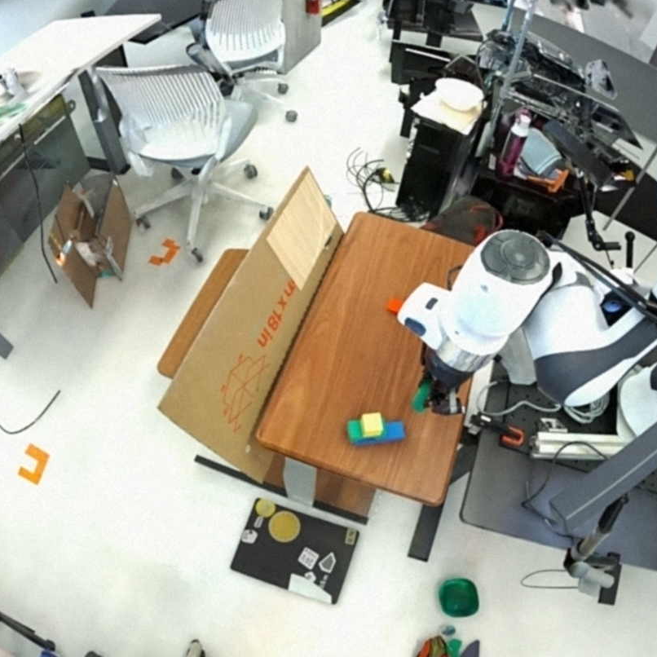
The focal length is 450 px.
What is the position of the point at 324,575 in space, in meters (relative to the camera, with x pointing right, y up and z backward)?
(-0.013, -0.765, -1.264)

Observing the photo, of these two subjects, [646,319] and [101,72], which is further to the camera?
[101,72]

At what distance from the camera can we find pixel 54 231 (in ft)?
4.845

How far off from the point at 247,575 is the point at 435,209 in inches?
66.40

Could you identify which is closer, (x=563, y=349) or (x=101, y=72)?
(x=563, y=349)

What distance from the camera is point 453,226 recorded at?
172.8 cm

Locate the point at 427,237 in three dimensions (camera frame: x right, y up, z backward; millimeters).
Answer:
(229, 213, -1024)

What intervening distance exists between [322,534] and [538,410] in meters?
0.842

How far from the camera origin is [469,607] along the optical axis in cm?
121.8

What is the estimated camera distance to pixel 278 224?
2.843 feet

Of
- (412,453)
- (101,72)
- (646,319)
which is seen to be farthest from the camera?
(101,72)

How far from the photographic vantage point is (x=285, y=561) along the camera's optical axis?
1.281 metres

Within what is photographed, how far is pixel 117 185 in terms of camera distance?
1.819m

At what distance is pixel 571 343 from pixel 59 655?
1661 mm

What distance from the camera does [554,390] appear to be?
0.430 meters

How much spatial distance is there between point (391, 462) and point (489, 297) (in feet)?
1.371

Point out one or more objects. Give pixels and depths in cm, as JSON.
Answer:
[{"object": "open carton", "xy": [99, 240], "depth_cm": 160.6}, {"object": "office chair", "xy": [169, 108], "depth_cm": 138.5}, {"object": "laptop", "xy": [266, 557], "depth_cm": 128.3}]

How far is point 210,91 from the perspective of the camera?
53.40 inches
